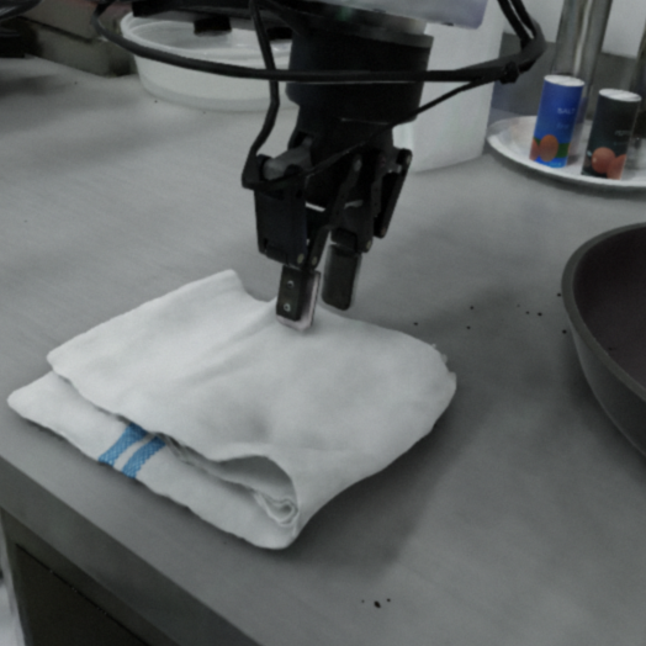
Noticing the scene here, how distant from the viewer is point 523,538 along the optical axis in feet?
1.133

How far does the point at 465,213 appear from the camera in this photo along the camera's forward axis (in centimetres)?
66.1

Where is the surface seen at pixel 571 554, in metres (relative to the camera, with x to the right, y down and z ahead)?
(0.112, 0.104, 0.339)

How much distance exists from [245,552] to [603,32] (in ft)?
2.175

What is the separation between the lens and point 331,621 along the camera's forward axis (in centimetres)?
30.5

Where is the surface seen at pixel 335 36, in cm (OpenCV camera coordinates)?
(0.6, -14.1, 36.0)

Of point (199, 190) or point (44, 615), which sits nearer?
point (44, 615)

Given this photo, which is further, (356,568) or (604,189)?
(604,189)

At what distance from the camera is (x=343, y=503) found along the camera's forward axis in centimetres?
35.9

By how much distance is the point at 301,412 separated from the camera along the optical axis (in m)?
0.368

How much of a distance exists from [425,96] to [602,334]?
327mm

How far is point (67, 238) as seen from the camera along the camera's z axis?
1.879 ft

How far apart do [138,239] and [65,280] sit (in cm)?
7.6

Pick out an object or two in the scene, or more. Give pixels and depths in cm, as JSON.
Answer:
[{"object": "small dark pepper can", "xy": [618, 121], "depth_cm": 70.2}, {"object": "small blue salt can", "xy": [557, 142], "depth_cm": 75.9}, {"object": "white folded towel", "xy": [294, 407], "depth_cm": 37.3}]

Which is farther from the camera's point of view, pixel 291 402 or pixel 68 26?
pixel 68 26

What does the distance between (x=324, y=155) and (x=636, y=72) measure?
1.702 ft

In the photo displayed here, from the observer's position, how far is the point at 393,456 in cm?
36.0

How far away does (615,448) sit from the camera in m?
0.401
